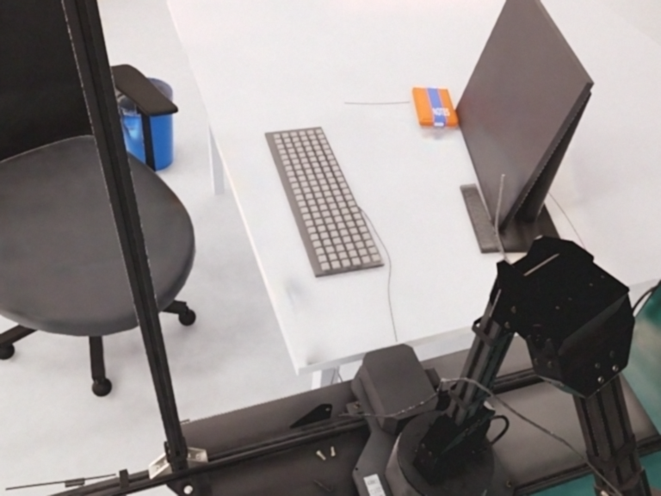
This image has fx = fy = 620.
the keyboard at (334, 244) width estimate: 0.14 m
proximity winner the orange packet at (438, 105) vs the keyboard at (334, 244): The keyboard
